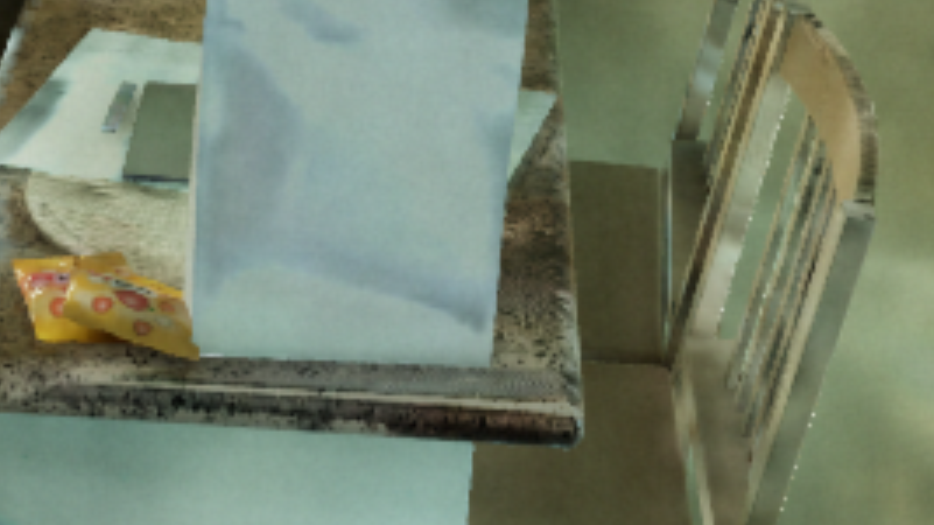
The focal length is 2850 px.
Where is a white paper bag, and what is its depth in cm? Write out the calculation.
Pixel: (299, 250)
Edges: (193, 121), (510, 150)
Apparent size = √((510 − 193)² + (150 − 121)²) = 318 px
Actual size ≈ 22.1 cm
Distance from the camera = focal length × actual size / apparent size = 2850 × 22.1 / 318 = 198.1 cm
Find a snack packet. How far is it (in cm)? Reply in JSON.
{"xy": [145, 316], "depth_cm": 206.2}
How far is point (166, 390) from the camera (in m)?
2.024
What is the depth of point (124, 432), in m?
2.052
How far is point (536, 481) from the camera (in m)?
2.489
